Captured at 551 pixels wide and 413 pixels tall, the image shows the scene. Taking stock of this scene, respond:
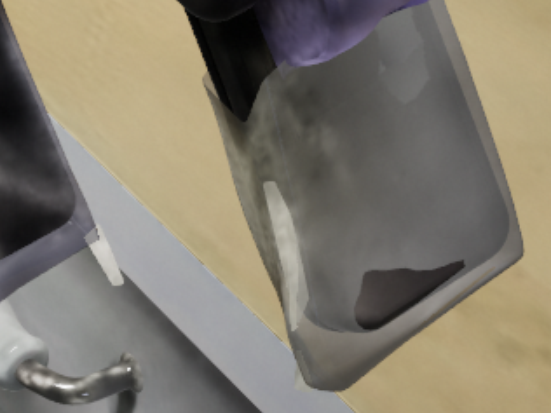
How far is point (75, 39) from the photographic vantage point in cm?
77.8

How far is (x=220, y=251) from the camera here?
0.707 m

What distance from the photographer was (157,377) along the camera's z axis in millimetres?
785

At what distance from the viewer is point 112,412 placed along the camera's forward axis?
0.816 meters

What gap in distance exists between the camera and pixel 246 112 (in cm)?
24.6

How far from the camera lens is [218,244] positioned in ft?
2.327

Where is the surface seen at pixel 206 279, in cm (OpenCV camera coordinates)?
(-1.8, 1.9, 70.4)

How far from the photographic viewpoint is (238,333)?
0.698 meters

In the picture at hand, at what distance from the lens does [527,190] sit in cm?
74.2

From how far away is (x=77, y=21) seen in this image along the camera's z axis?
78.5 cm
